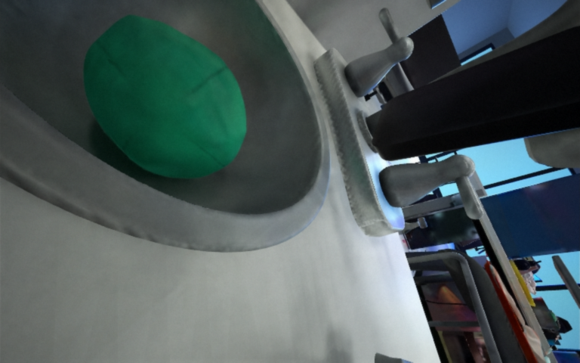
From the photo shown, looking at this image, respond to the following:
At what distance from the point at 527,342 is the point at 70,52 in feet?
3.388

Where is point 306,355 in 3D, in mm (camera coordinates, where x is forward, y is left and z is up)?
(71, -5, -56)

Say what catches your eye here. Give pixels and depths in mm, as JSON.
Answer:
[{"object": "red-orange strip", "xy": [511, 311], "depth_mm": 670}, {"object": "tap handle", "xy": [359, 80], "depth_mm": 176}, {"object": "chair", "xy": [466, 271], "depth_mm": 778}]

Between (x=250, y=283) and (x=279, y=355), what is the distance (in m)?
0.022

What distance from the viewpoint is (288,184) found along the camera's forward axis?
12.8 centimetres

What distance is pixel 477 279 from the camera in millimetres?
762

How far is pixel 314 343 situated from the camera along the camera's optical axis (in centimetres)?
7.6

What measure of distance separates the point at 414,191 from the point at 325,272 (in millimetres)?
82

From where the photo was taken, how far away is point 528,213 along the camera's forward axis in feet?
3.091

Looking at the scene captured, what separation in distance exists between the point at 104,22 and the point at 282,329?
15.7cm

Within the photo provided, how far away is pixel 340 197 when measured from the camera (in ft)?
0.441

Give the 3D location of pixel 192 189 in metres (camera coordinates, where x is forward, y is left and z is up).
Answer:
(0.118, 0.052, -0.004)

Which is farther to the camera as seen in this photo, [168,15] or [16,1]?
[168,15]

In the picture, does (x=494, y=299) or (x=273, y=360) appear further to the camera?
(x=494, y=299)

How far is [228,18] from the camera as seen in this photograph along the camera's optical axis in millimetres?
143

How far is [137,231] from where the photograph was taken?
0.047 m

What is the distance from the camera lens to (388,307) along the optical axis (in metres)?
0.133

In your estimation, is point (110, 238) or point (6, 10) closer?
point (110, 238)
